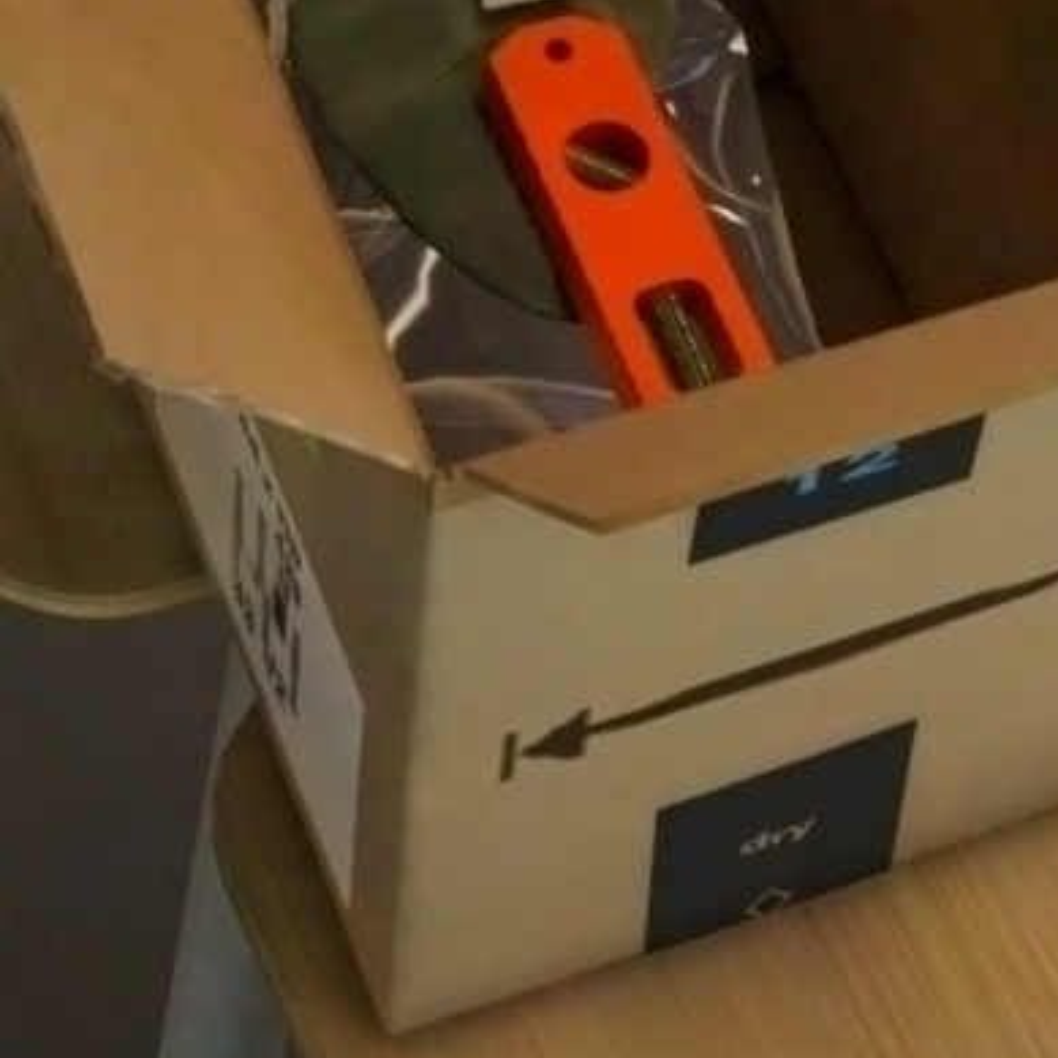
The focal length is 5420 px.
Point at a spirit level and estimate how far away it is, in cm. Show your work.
Position in the image: (599, 229)
Edges: (549, 240), (690, 176)
Span in the image = √((690 - 549)² + (240 - 176)²) = 155 px
True span ≈ 3.9 cm
Distance = focal length × true span / span in the image = 5420 × 3.9 / 155 = 136.4 cm
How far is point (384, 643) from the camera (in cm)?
120.1
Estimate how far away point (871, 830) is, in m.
1.346
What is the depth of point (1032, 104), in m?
1.331
